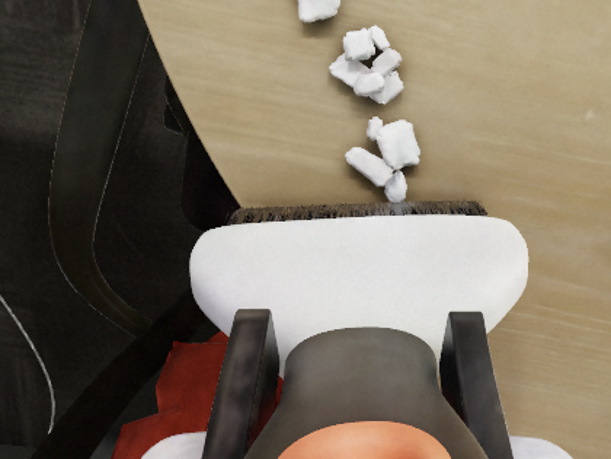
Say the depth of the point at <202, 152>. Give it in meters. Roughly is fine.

about 0.56 m

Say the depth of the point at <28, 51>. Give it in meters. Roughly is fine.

about 1.03 m

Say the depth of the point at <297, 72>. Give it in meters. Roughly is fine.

about 0.28 m

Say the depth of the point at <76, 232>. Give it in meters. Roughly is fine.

about 0.45 m

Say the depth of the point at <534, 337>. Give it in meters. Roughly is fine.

about 0.33 m

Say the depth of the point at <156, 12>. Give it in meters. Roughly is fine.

about 0.28 m

